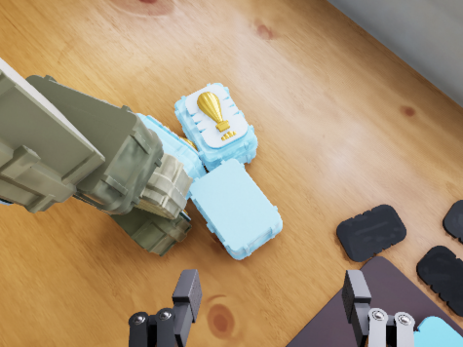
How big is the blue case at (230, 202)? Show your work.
True span ≈ 9.7 cm
Edge pixels: (208, 173), (263, 244)
Span in pixels = √((263 − 208)² + (244 − 173)²) = 90 px
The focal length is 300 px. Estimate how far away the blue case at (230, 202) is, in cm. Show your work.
Depth = focal length × true span / span in pixels = 300 × 9.7 / 90 = 32.3 cm
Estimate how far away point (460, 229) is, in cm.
35.8
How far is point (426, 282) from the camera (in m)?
0.341
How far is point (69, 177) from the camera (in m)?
0.169
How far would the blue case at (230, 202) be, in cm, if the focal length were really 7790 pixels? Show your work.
Depth = focal length × true span / span in pixels = 7790 × 9.7 / 90 = 839.6 cm
